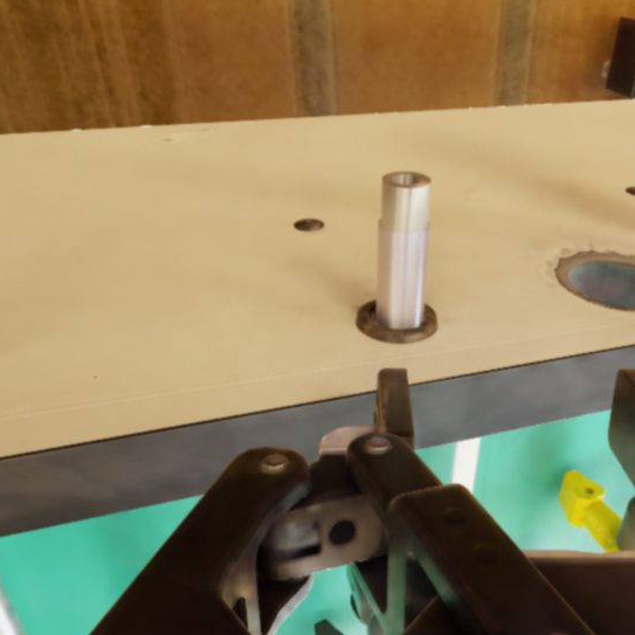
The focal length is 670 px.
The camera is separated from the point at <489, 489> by sixteen inches.
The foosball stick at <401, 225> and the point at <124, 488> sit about four inches from each other.
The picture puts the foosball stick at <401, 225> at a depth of eight inches.
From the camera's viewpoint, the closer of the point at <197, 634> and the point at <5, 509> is the point at <197, 634>.
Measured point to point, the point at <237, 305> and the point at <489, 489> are nine inches apart.
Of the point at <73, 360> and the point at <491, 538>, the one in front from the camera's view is the point at <491, 538>.
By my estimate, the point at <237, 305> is nine inches from the camera.
